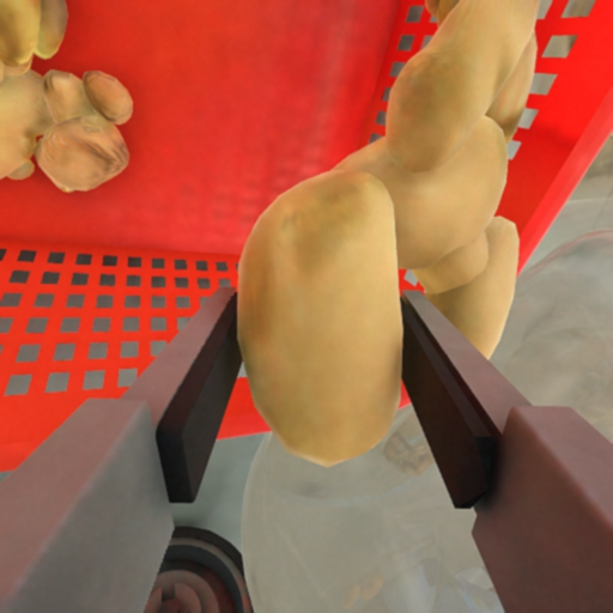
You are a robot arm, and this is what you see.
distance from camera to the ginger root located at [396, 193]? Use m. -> ~0.069 m
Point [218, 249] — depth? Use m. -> ~0.187 m
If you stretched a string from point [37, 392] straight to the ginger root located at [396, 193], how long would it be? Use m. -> ~0.123 m
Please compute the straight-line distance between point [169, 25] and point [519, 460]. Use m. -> ~0.171 m
